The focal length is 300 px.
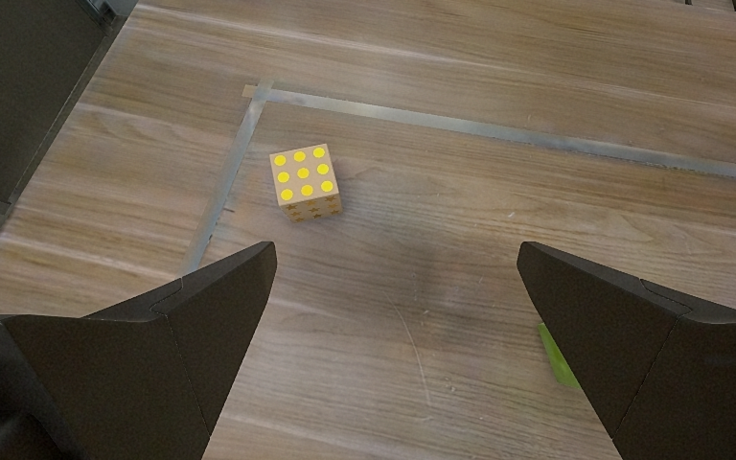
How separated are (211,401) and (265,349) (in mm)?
243

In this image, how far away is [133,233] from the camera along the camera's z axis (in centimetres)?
33.0

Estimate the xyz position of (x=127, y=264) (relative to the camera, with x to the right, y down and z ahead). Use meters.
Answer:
(-0.252, 0.036, 0.320)

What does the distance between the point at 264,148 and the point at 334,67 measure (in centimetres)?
14.4

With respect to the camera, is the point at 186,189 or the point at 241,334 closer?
the point at 241,334

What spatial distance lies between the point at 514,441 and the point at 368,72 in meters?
0.433

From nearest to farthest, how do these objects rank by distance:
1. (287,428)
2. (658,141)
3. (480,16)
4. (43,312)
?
(287,428) < (43,312) < (658,141) < (480,16)

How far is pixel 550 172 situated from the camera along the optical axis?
353mm

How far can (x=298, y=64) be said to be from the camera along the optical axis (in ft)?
1.305

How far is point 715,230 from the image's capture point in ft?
1.095

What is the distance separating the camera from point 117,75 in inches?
15.41

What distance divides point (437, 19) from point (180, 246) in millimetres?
440

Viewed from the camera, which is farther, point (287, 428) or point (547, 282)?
point (287, 428)

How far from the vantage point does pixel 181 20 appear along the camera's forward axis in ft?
1.375

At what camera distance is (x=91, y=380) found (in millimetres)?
44

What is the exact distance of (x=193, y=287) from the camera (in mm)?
69

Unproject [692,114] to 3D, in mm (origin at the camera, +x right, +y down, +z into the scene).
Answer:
(403, -143, 378)

